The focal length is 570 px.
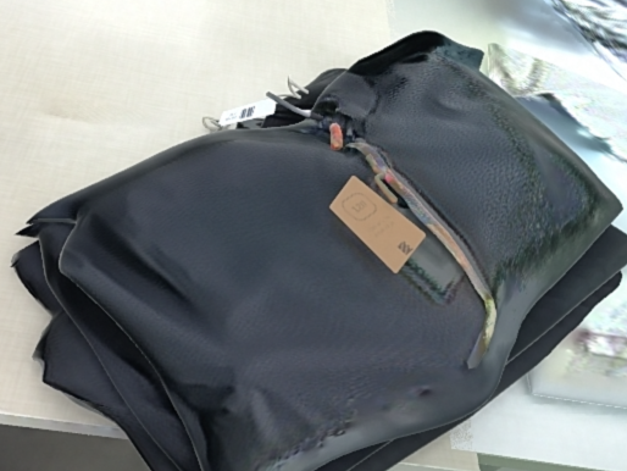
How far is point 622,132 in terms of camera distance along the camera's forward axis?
95.6 cm

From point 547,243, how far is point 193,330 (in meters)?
0.386

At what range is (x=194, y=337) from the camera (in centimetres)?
44.1

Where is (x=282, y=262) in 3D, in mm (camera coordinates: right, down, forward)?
(-30, 26, 512)

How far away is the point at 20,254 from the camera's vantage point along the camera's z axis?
52.4cm

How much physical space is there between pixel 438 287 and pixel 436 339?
0.174 feet

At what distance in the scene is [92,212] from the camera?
1.639 ft

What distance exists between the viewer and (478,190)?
631 millimetres

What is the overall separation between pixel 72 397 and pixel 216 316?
13.6cm

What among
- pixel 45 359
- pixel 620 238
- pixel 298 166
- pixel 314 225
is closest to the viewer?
pixel 45 359

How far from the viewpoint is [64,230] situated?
51.6 centimetres

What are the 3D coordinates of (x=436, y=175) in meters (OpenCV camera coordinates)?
(0.127, -0.062, 0.650)

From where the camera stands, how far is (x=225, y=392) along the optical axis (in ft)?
1.379

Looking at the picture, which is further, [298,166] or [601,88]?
[601,88]

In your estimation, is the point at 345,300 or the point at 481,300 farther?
the point at 481,300

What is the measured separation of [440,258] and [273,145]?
20.6 cm

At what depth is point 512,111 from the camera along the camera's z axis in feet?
2.400

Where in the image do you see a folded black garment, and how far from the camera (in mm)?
[328, 251], 547 mm
